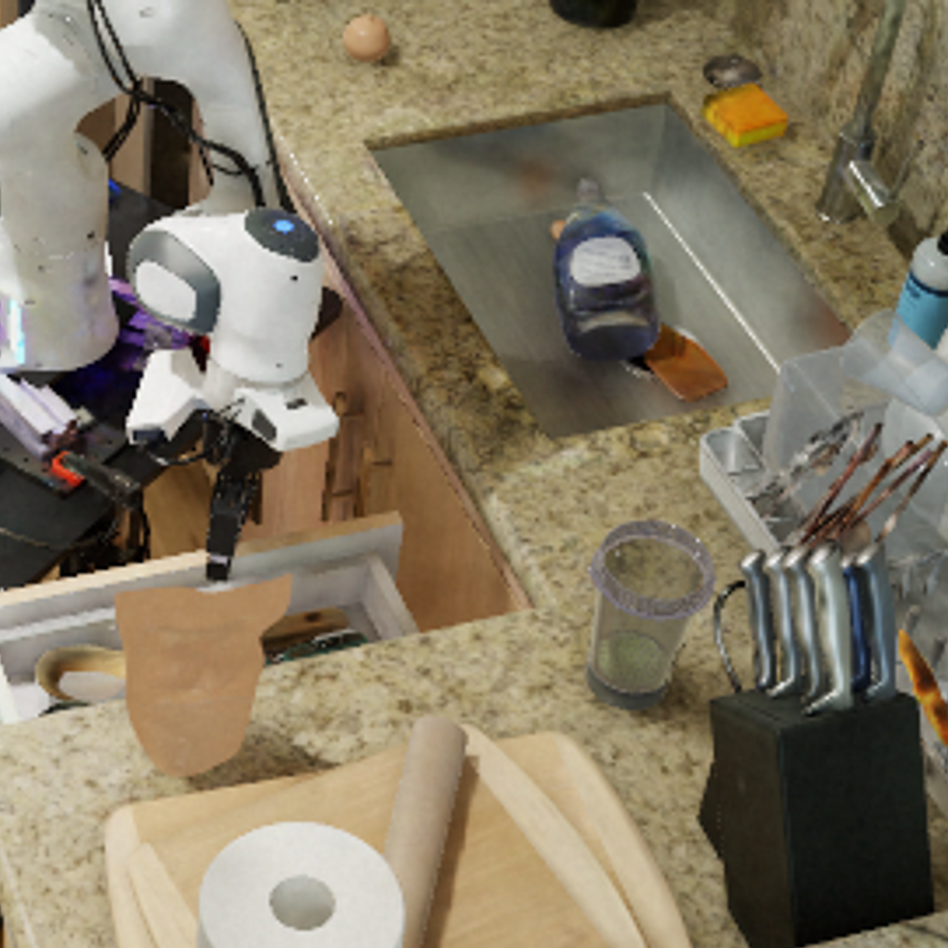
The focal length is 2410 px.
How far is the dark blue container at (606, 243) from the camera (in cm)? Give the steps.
Real size ≈ 11.4 cm
Opposite edges: (553, 283), (654, 271)
Size in the image = √((654 − 553)² + (283 − 271)²) = 102 px
Depth = focal length × real size ÷ size in the image = 2410 × 11.4 ÷ 102 = 269.4 cm
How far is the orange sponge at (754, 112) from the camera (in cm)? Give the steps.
Real size ≈ 8.1 cm
Opposite edges: (710, 124), (779, 106)
Size in the image = √((779 − 710)² + (124 − 106)²) = 71 px
Depth = focal length × real size ÷ size in the image = 2410 × 8.1 ÷ 71 = 274.9 cm
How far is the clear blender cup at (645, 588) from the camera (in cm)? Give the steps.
Real size ≈ 17.0 cm
Opposite edges: (596, 695), (675, 525)
Size in the image = √((675 − 596)² + (695 − 525)²) = 187 px
Depth = focal length × real size ÷ size in the image = 2410 × 17.0 ÷ 187 = 219.1 cm
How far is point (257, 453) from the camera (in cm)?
215.2
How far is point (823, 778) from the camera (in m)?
1.87
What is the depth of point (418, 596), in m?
2.67
